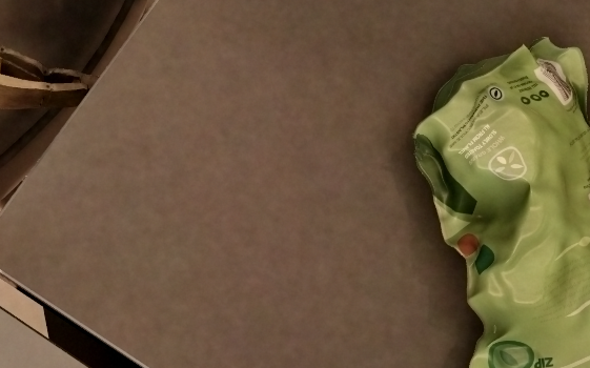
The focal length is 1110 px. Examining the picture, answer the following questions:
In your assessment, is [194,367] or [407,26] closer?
[194,367]

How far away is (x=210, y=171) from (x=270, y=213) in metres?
0.044

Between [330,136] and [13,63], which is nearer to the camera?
[330,136]

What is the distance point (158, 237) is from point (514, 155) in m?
0.208

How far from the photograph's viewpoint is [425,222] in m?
0.678

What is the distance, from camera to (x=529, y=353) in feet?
2.063

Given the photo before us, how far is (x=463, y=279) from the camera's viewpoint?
0.673m

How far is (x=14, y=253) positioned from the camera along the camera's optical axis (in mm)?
624

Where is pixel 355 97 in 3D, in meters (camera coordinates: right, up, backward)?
(0.037, 0.054, -0.692)

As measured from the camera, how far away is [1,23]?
1.219m

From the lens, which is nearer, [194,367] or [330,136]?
[194,367]

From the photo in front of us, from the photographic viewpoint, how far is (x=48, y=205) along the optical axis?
63.6cm

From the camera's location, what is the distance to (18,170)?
4.715 ft

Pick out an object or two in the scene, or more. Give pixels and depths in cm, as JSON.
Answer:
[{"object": "green bag", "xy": [566, 294], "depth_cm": 62.4}]

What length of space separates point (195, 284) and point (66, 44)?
2.502 ft

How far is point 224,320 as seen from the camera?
638mm

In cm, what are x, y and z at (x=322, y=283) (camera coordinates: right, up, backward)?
(1.6, -5.9, -65.5)

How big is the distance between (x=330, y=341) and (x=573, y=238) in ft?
0.484
